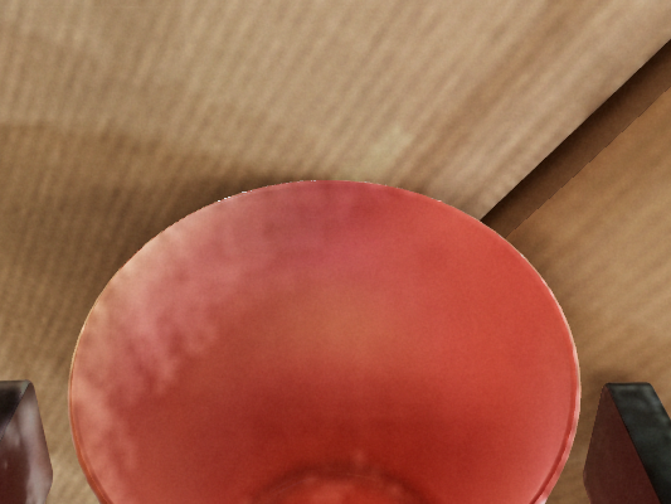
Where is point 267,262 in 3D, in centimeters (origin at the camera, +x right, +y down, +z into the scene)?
(-1.3, 0.2, 15.0)

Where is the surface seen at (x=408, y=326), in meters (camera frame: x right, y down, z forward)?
(0.015, 0.015, 0.160)

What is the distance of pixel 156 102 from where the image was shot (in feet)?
0.454

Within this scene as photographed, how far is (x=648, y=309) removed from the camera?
0.435 feet

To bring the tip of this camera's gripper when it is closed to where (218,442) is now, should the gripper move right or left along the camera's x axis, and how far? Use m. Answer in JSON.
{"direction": "left", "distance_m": 0.022}

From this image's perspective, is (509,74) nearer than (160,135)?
Yes

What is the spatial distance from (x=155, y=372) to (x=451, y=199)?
0.200 feet

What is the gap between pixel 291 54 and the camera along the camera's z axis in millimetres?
127

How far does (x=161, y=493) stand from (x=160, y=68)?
7.8 cm

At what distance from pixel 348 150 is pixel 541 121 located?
0.105ft

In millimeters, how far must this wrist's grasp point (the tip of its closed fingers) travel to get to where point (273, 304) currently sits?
25

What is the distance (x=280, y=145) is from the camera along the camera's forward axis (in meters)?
0.138

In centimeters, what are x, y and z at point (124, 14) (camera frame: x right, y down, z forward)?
(-3.4, -3.8, 12.9)

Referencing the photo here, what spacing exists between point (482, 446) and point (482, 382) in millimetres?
16

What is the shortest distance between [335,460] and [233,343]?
57 millimetres

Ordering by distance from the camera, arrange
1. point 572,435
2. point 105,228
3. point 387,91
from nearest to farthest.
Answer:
point 572,435 → point 387,91 → point 105,228

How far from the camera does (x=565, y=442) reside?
10.5 centimetres

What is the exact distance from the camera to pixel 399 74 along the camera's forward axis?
0.412ft

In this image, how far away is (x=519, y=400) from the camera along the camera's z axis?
0.138m

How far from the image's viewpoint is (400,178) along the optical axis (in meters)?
0.138

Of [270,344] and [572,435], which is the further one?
[270,344]

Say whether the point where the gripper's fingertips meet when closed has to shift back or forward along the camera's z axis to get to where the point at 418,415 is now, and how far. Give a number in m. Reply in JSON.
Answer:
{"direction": "forward", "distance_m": 0.040}

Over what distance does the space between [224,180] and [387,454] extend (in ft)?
0.279

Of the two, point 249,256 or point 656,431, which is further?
point 249,256

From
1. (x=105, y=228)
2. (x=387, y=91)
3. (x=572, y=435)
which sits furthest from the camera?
(x=105, y=228)

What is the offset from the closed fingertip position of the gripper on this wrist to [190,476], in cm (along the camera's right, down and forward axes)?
(-2.7, 2.5, 2.8)

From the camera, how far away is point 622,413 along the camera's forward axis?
114mm
